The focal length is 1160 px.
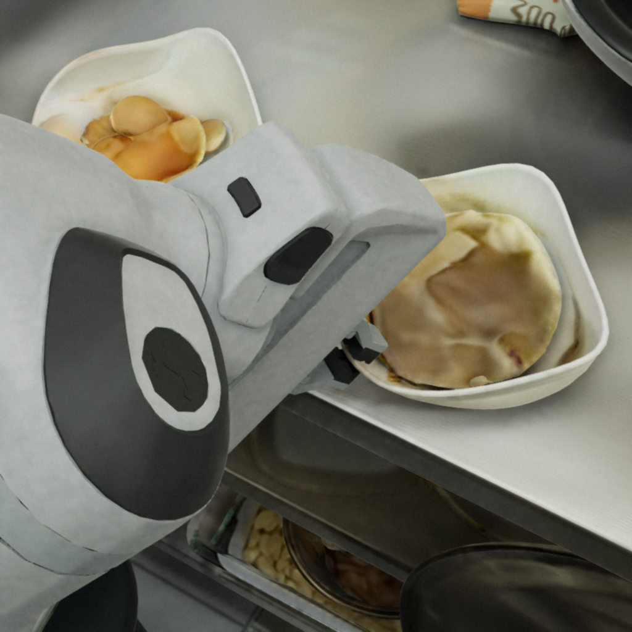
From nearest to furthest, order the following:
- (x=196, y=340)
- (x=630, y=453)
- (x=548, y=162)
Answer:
(x=196, y=340) < (x=630, y=453) < (x=548, y=162)

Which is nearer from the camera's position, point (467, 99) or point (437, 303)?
point (437, 303)

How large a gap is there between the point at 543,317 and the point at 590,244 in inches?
3.43

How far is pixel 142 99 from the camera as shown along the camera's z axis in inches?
30.41

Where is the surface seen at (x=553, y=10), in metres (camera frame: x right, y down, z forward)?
(0.167, -0.215, 0.816)

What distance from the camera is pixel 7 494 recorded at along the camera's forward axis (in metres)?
0.386

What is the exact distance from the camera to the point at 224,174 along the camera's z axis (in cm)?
51.3

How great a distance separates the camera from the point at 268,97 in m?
0.799

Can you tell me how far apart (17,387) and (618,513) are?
0.363 meters

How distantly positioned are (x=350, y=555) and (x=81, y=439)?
0.838 m

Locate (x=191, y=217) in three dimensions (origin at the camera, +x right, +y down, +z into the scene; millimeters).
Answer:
(-52, -41, 487)

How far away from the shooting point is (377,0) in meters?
0.846

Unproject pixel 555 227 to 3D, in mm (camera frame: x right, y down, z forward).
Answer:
(141, -52, 681)

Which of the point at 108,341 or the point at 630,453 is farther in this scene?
the point at 630,453

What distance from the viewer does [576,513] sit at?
2.040ft

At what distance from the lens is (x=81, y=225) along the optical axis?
42.9cm

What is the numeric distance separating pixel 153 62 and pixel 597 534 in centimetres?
42.6

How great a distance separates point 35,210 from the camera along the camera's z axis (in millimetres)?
414

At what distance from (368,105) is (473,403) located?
25.9 centimetres

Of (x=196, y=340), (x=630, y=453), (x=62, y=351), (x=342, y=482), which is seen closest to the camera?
(x=62, y=351)

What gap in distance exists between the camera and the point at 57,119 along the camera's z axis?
0.764m

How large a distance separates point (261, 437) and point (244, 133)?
0.356m

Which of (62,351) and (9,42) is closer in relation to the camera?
(62,351)
